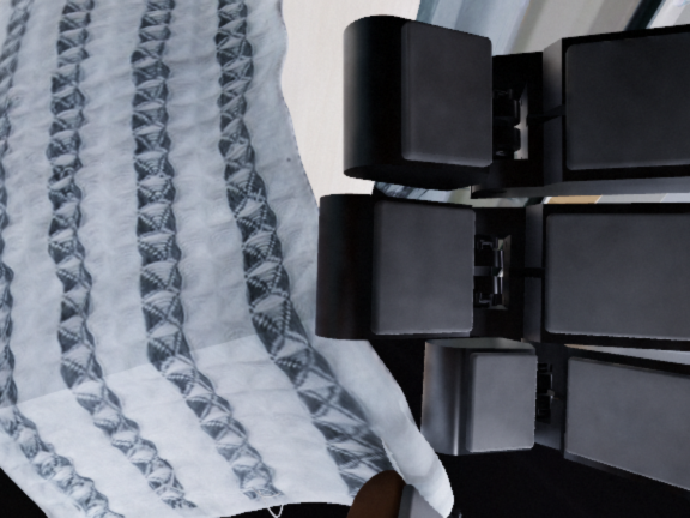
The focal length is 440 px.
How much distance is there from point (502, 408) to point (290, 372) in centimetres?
5.9

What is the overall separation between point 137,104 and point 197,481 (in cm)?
13.6

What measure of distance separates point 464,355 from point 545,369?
3.6 centimetres

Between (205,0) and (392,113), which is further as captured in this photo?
(205,0)

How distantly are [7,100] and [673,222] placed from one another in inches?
9.08

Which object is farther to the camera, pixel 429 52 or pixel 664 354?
pixel 664 354

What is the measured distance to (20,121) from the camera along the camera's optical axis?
17.6 centimetres

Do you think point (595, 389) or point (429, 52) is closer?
point (429, 52)

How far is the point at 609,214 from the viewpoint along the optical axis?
3.65 inches

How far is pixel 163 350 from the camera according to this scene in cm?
13.4

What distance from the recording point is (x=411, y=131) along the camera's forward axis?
0.272 feet

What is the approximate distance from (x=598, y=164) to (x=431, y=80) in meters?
0.04

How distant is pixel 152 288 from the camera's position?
138 millimetres

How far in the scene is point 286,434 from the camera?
13.8 cm

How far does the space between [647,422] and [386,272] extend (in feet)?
0.26

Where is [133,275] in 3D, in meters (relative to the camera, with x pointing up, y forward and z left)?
(-0.005, 0.141, 0.066)

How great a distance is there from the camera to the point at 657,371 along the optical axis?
4.20 inches

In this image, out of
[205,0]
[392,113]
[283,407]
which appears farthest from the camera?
[205,0]

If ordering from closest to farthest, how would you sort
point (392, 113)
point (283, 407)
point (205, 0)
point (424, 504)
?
point (392, 113) → point (424, 504) → point (283, 407) → point (205, 0)

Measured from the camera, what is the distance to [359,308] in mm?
86

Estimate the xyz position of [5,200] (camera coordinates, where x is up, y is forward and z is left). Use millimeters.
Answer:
(21, 167, 124)

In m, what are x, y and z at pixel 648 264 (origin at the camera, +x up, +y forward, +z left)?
(-0.001, 0.090, -0.063)

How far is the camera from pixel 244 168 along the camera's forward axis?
14.0 centimetres
